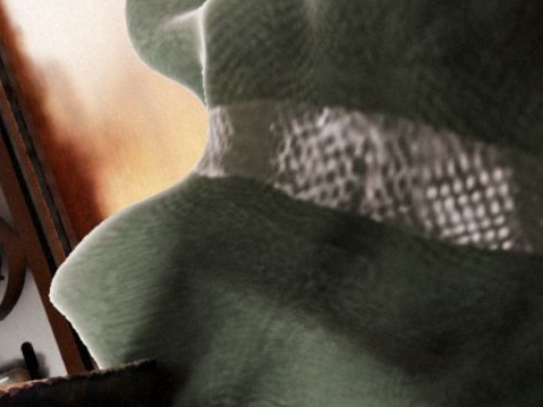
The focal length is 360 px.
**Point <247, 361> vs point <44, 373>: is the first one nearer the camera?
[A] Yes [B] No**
A

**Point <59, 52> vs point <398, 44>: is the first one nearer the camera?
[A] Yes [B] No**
B

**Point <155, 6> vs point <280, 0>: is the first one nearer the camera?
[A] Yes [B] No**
B

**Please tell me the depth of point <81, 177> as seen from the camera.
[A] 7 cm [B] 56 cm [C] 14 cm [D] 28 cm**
D

